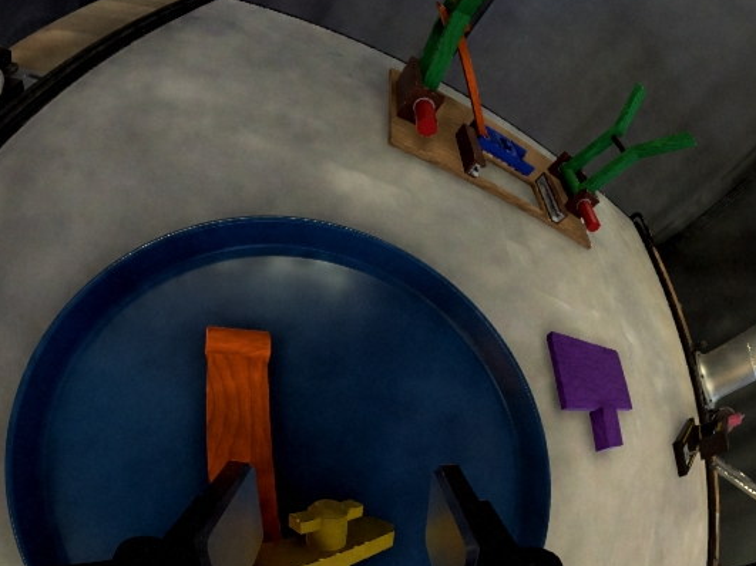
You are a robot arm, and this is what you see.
L/R offset to the purple t-shaped board seen at (583, 363) from the tips?
1. 195 mm right
2. 195 mm left
Answer: 1.
How far must the jaws travel forward to reach the level of the strut seen at (467, 63)?
1. 182 mm
2. 366 mm
Answer: 1.
For the fingers to point straight at the strut seen at (467, 63), how much horizontal and vertical travel is needed?
1. 113 mm left and 286 mm down
2. 113 mm left and 286 mm up
3. 113 mm right and 286 mm down
4. 113 mm right and 286 mm up
Answer: 4.
